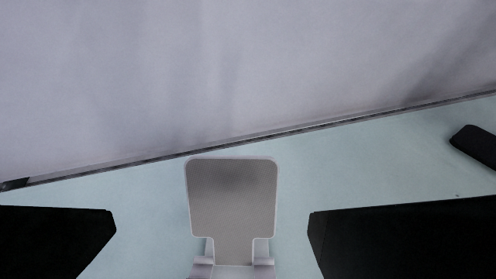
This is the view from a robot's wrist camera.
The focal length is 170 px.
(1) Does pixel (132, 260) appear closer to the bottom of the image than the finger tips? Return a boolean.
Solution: True
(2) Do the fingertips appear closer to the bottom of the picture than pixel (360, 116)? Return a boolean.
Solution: True
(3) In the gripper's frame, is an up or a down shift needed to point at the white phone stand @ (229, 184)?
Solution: Down
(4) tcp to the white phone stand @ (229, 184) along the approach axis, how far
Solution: 4.2cm
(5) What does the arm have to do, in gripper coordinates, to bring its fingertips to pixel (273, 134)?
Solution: Right by 6.2cm, down by 3.3cm and forward by 23.5cm
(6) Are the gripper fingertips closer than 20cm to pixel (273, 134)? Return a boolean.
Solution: False
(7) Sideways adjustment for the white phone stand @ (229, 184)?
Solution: Right by 0.5cm
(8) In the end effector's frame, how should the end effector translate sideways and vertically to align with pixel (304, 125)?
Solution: Right by 12.0cm and down by 2.0cm
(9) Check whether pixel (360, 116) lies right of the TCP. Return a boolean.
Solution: True
